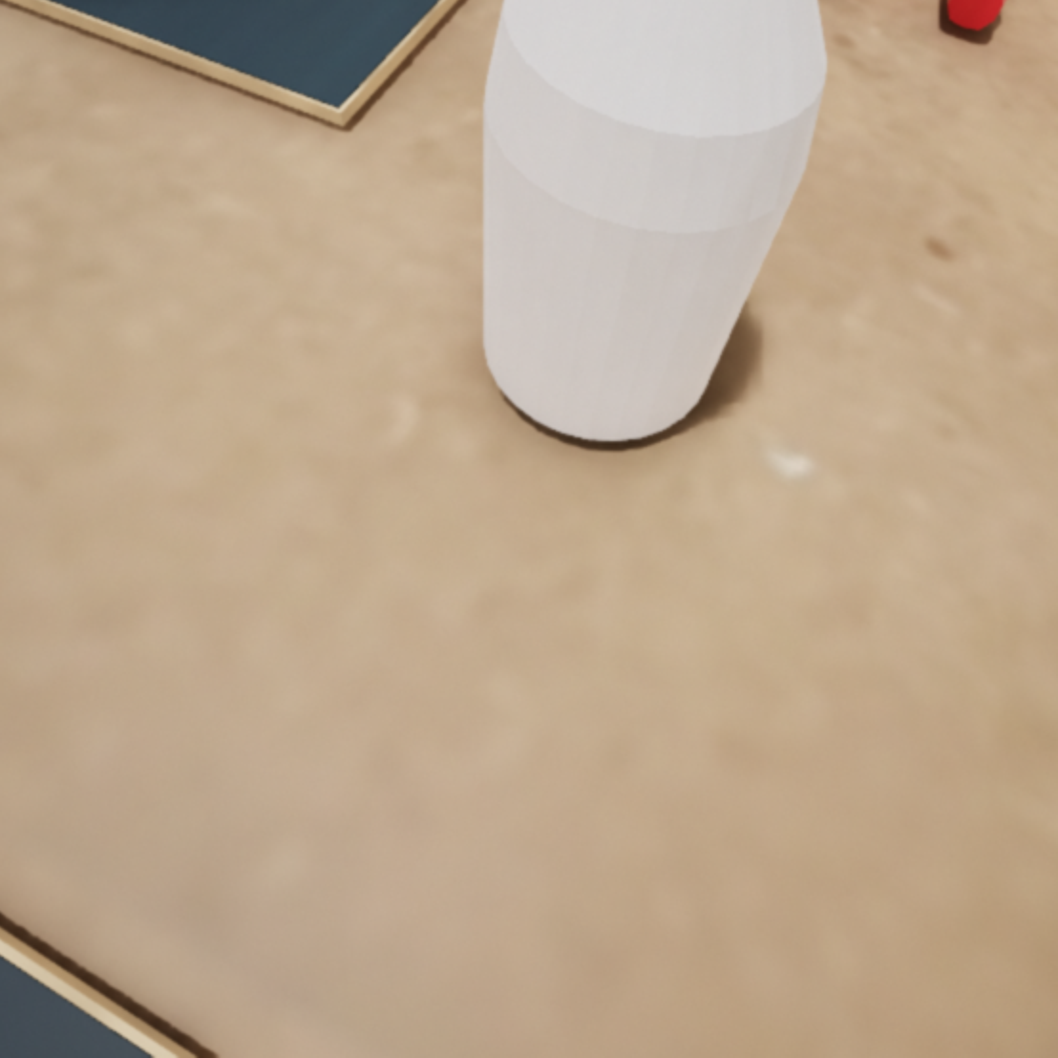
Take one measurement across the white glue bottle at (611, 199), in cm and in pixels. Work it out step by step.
Real span ≈ 3.7 cm
Opposite edges: (483, 199), (792, 199)
Apparent span = 792 - 483 = 309 px
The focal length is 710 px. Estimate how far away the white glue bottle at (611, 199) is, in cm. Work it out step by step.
Depth = focal length × real span / apparent span = 710 × 3.7 / 309 = 8.5 cm
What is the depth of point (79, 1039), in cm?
7.2
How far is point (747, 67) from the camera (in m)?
0.068
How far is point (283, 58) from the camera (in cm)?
14.5
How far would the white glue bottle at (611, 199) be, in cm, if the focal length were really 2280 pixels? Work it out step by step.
Depth = focal length × real span / apparent span = 2280 × 3.7 / 309 = 27.3 cm
